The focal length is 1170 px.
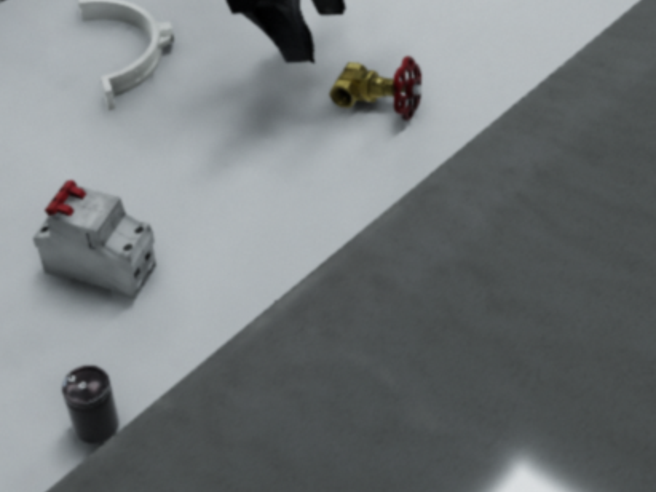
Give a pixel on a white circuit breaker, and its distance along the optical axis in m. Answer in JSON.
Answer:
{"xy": [90, 248], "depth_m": 0.803}

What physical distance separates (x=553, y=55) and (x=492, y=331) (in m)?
0.396

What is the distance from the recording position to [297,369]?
67.1 cm

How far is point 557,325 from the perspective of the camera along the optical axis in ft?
2.267

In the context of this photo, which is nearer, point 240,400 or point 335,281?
point 240,400

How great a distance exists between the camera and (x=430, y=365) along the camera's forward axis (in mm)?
673

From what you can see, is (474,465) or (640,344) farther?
(640,344)

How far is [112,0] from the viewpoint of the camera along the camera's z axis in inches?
40.65

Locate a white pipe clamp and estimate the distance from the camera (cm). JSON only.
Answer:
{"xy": [99, 10], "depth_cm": 103.9}

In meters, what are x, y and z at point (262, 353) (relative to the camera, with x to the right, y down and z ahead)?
(-0.038, 0.062, 0.679)

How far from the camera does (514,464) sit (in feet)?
2.065

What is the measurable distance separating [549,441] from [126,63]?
1.769 ft

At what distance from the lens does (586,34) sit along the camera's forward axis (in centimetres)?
102.4

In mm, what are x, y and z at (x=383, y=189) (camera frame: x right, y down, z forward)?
(43, -44, 899)

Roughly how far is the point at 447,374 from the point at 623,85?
288 mm

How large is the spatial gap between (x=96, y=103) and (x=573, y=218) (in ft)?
1.401

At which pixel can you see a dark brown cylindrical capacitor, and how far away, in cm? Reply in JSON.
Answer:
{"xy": [90, 392], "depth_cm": 72.4}

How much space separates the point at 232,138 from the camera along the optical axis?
0.940m

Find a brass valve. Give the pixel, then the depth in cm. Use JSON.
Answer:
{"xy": [353, 80], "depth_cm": 95.0}

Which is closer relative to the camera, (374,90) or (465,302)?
(465,302)

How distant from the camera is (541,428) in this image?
644 millimetres
